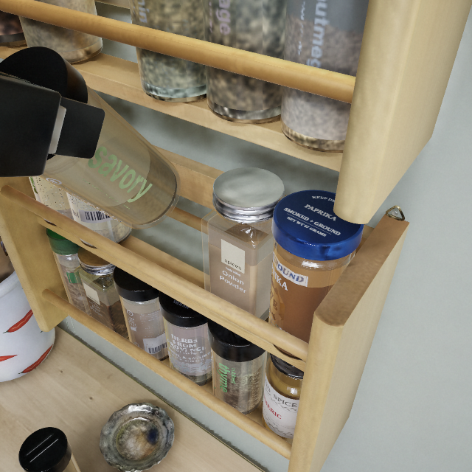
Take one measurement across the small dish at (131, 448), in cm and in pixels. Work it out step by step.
Actual size ≈ 9.2 cm
Opposite edges: (100, 436), (173, 436)
Size in the image = 173 − 100 = 73 px
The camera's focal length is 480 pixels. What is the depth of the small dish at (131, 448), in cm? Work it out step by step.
Depth = focal length × actual size ÷ size in the image = 480 × 9.2 ÷ 73 = 60.5 cm
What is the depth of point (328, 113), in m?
0.204
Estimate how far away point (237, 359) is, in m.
0.368
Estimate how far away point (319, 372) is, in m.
0.258
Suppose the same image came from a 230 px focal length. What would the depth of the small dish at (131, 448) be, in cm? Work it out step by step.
Depth = focal length × actual size ÷ size in the image = 230 × 9.2 ÷ 73 = 29.0 cm
